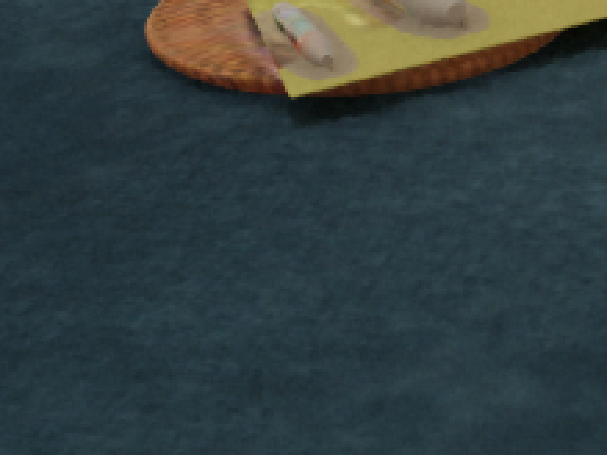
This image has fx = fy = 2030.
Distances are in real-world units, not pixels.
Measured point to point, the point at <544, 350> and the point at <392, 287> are 2.2 in apart.
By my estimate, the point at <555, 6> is 28.2 in from the camera.
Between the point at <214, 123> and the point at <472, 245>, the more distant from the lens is the point at <214, 123>.
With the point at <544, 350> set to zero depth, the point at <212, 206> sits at 3.9 in.
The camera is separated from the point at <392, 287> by 22.0 in.
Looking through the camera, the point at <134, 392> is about 20.5 in away.
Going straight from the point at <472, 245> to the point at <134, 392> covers 4.5 in.
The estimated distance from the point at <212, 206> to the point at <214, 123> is 2.6 in.
